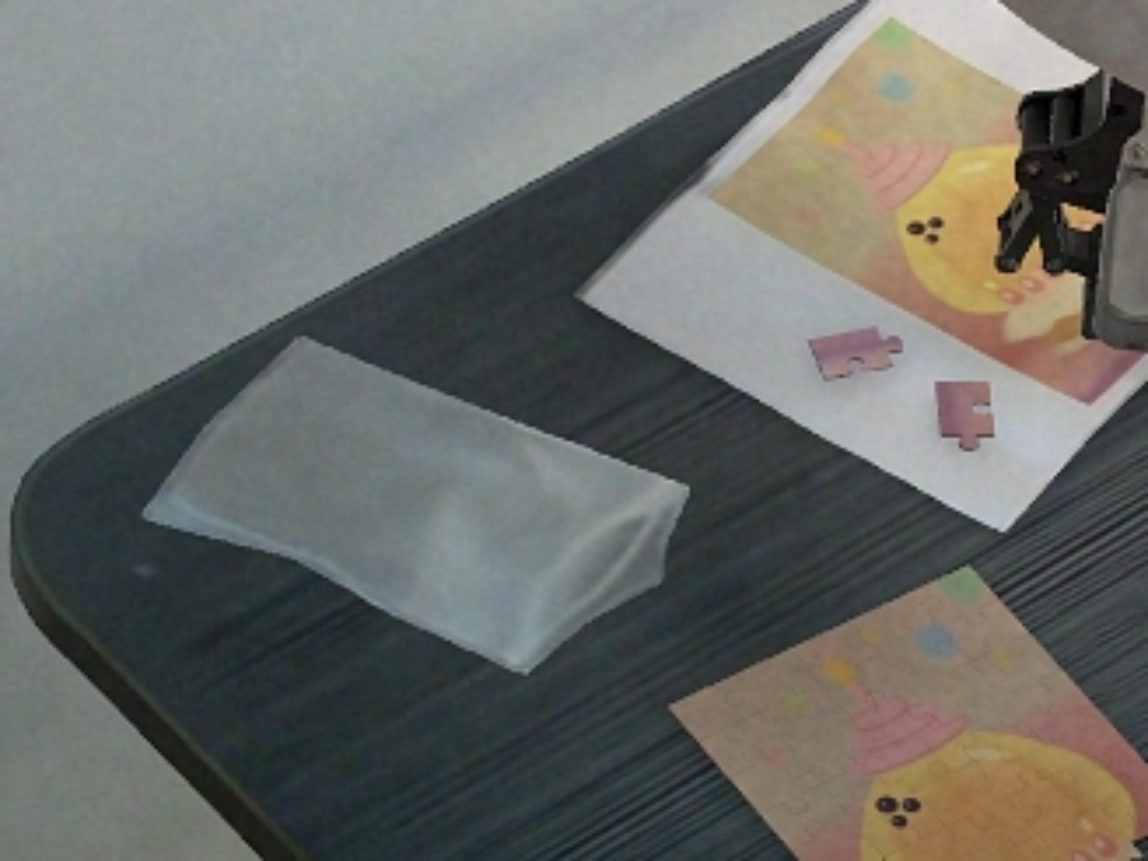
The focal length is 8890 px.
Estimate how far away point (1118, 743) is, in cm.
248.1
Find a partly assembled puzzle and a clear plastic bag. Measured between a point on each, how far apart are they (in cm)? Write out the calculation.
Partly assembled puzzle: pixel (901, 740), depth ≈ 247.4 cm
Clear plastic bag: pixel (470, 530), depth ≈ 251.0 cm
Offset across the image ≈ 13.5 cm
Depth offset = 251.0 − 247.4 = 3.6 cm
Distance = √(offset across the image² + depth offset²) = √(13.5² + 3.6²) = 14.0 cm
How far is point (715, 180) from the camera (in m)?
2.621
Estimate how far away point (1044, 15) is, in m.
2.022
